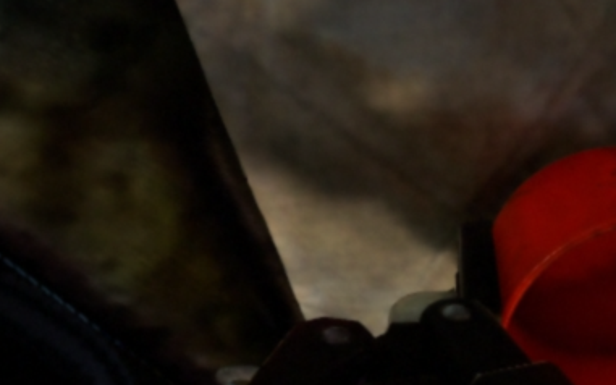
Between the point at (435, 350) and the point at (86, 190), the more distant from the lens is the point at (86, 190).
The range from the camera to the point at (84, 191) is 0.188 meters.
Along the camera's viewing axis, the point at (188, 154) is 0.177 meters out.
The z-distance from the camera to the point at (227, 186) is 0.182 meters.
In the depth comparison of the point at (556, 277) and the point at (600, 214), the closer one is the point at (600, 214).
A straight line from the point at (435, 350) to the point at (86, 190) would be 0.102 meters long.
